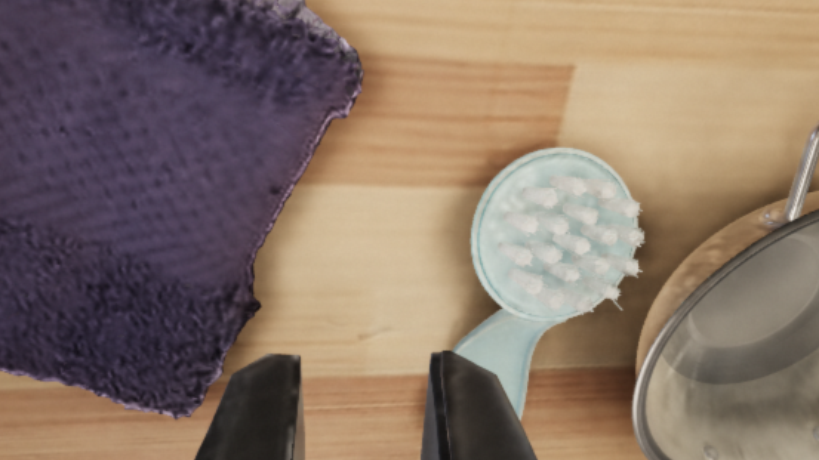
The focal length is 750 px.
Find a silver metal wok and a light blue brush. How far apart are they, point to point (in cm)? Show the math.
Silver metal wok: pixel (775, 407), depth ≈ 22.2 cm
Light blue brush: pixel (582, 215), depth ≈ 16.2 cm
Offset in the image plane ≈ 9.4 cm
Depth offset = 22.2 - 16.2 = 6.0 cm
Straight-line distance = sqrt(offset in the image plane^2 + depth offset^2) = sqrt(9.4^2 + 6.0^2) = 11.2 cm
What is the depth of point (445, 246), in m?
0.19
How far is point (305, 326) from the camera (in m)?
0.20
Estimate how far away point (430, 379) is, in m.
0.13
